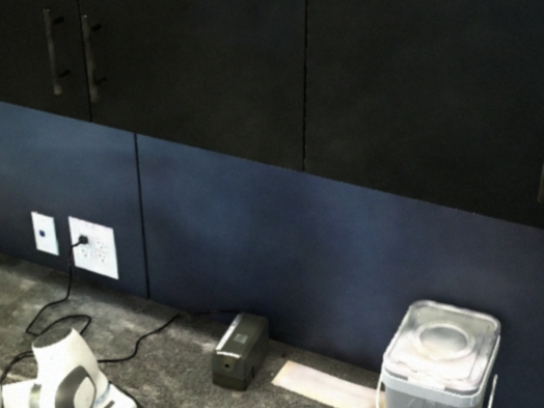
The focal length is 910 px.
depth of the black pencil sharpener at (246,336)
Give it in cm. 201
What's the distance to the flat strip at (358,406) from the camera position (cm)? 196
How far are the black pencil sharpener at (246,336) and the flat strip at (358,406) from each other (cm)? 29
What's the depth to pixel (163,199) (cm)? 212
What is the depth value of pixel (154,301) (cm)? 229
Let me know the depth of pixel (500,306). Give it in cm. 182
